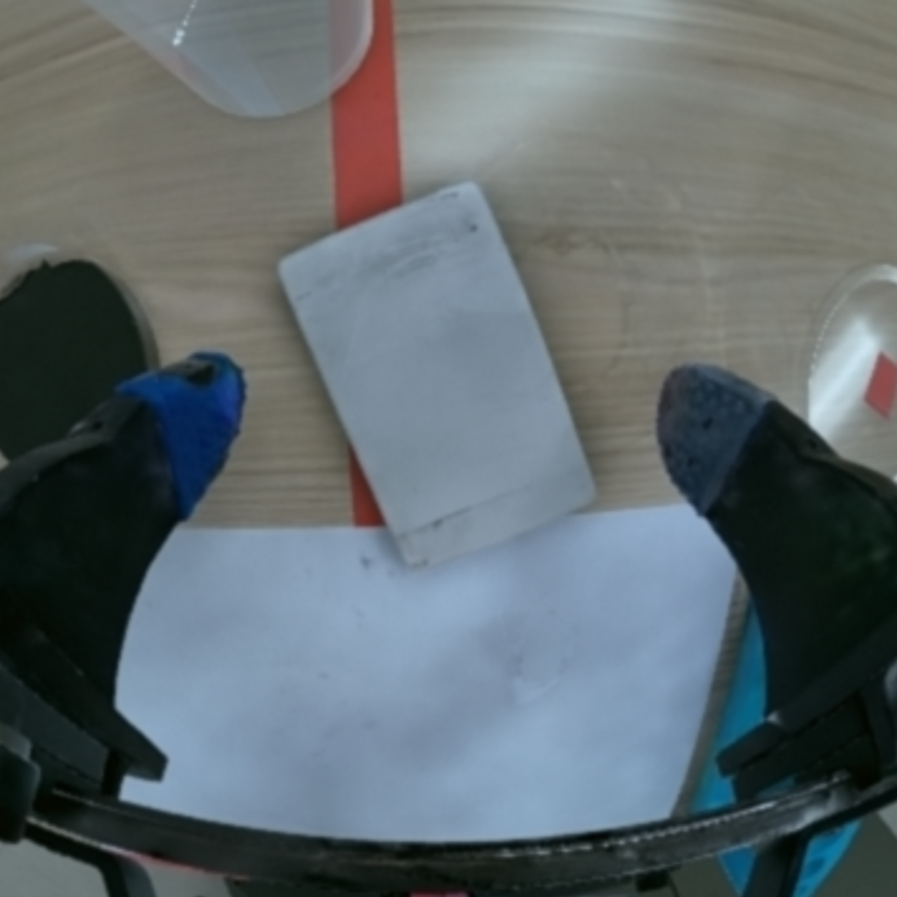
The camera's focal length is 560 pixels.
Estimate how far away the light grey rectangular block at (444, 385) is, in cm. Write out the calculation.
True size ≈ 10.1 cm
Edge pixels: (373, 216), (508, 538)
Size in the image = √((508 - 373)² + (538 - 216)²) = 349 px
Depth = focal length × true size / size in the image = 560 × 10.1 / 349 = 16.2 cm
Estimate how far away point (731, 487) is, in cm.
9.4
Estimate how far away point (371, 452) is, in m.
0.16
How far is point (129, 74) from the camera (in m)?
0.16
